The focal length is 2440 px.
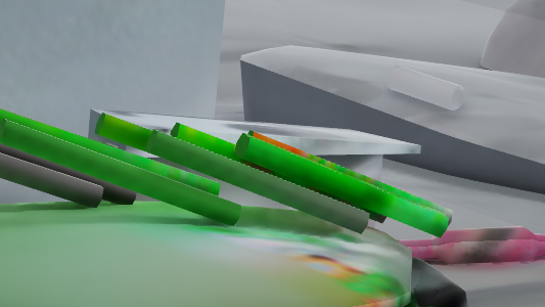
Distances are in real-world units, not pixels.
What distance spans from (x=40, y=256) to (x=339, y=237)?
0.150m

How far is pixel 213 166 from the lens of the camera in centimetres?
100.4

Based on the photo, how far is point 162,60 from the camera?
46.82 inches

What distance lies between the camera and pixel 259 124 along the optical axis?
1143 millimetres

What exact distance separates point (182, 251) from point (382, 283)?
87 millimetres

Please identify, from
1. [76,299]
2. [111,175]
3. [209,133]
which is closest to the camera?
[76,299]

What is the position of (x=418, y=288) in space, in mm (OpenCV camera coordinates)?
(61, 56, 1023)

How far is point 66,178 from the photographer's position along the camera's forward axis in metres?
1.010

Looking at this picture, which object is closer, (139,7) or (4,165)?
(4,165)

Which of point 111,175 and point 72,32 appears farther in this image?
point 72,32

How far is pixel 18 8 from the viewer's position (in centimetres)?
115.0

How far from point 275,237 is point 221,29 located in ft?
0.734

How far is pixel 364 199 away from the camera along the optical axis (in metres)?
1.032

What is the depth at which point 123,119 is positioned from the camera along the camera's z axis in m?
1.093

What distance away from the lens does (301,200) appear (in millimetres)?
1019

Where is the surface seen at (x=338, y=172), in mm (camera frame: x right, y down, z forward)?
(28, 8, 1040)

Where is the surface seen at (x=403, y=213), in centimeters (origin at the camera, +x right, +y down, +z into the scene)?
(5.6, 2.6, 103.9)

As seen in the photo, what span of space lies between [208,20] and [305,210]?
201mm

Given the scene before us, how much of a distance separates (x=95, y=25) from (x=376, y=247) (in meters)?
0.213

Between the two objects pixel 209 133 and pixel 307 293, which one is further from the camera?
pixel 209 133

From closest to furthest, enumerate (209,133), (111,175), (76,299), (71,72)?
(76,299) < (111,175) < (209,133) < (71,72)

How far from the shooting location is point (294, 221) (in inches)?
41.09

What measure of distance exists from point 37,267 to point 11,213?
74 millimetres
